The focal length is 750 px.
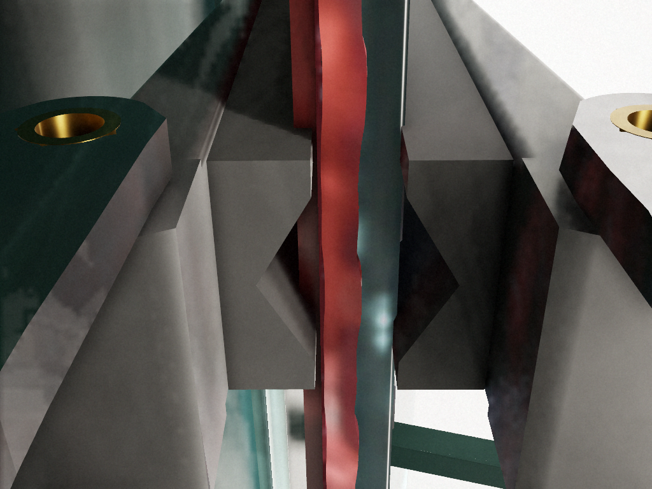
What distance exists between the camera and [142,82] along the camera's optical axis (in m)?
0.23

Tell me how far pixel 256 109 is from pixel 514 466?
0.04 m

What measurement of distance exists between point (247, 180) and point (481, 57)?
0.03 m

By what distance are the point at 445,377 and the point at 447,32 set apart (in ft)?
0.13

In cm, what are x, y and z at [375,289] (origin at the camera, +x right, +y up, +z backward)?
(0.4, -0.4, -6.7)

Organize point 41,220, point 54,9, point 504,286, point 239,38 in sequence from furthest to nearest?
point 54,9 → point 239,38 → point 504,286 → point 41,220

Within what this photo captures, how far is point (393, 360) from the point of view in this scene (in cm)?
6.8

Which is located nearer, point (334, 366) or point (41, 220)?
point (41, 220)

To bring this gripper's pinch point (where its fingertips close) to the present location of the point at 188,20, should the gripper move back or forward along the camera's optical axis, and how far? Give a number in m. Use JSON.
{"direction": "forward", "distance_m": 0.154}

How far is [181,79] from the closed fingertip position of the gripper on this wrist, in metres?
0.04

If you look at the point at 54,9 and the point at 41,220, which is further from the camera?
the point at 54,9

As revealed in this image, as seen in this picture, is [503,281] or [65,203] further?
[503,281]

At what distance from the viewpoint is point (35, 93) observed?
18.1 centimetres

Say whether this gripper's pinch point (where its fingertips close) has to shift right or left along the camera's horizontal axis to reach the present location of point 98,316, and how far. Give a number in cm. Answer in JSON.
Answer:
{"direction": "left", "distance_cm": 1.6}

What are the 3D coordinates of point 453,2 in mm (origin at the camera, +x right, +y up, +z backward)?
(16, 30, -93)

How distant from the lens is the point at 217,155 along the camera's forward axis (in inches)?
2.16

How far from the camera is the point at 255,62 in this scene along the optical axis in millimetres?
75

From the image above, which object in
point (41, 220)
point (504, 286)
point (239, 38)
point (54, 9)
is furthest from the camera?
point (54, 9)

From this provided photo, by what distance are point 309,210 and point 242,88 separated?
1.4cm

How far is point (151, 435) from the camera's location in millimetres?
50

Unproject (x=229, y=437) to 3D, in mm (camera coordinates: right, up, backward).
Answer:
(-48, -95, -370)

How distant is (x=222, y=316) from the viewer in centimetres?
6.1

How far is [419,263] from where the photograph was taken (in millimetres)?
69

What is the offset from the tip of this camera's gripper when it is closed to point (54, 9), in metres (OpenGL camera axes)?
(-0.069, 0.035, -0.080)

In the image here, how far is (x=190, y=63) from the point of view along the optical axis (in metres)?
0.07
